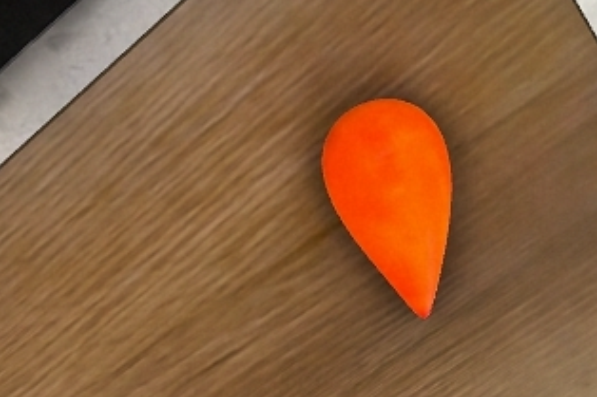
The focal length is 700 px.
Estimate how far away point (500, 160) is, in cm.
23.8
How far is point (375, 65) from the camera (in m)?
0.22
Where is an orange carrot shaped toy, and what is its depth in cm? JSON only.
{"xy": [411, 192], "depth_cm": 21.2}
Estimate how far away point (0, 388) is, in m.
0.26
